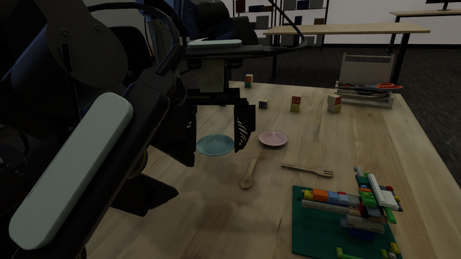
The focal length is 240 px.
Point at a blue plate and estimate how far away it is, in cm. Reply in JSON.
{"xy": [216, 146], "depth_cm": 49.4}
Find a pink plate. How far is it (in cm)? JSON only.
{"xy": [275, 139], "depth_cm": 69.1}
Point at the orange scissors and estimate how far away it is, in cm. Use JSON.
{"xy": [385, 87], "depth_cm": 83.8}
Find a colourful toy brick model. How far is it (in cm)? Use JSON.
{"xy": [348, 236], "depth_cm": 39.9}
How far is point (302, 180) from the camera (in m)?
0.533
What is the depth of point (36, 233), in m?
0.106
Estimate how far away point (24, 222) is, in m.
0.109
